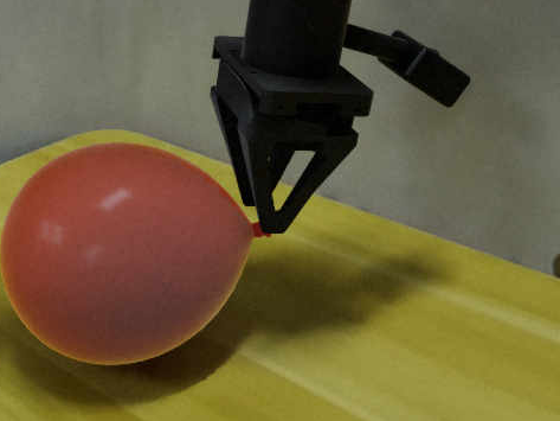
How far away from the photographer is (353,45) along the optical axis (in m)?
0.541

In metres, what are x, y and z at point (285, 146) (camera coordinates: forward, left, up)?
(0.528, -0.003, 0.036)

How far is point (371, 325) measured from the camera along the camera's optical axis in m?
0.604

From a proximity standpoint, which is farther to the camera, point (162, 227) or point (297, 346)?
point (297, 346)

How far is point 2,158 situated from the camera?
0.827m

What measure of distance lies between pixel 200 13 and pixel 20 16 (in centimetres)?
16.4

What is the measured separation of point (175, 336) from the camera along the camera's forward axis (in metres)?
0.524

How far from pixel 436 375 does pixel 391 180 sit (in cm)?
19.7

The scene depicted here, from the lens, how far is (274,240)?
27.58 inches

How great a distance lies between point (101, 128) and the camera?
2.928 feet

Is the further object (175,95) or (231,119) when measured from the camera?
(175,95)

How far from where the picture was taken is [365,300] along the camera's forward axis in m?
0.629

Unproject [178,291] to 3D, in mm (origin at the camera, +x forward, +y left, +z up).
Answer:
(504, 56, -44)

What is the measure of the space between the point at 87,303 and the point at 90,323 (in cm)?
1.3

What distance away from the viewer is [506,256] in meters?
0.679

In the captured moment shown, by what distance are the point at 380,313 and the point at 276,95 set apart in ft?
0.630

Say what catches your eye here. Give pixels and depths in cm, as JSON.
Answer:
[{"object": "inflated red balloon", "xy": [153, 249], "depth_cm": 49.3}]
